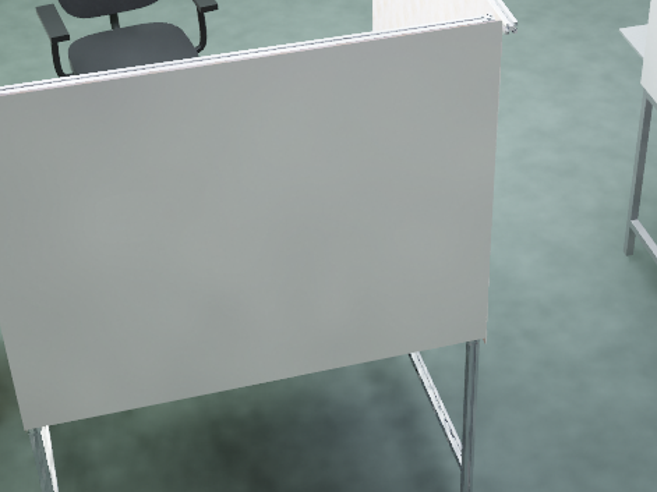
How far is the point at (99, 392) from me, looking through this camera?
about 3.69 m
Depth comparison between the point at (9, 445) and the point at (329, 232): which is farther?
the point at (9, 445)
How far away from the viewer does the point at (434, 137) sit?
about 3.47 m
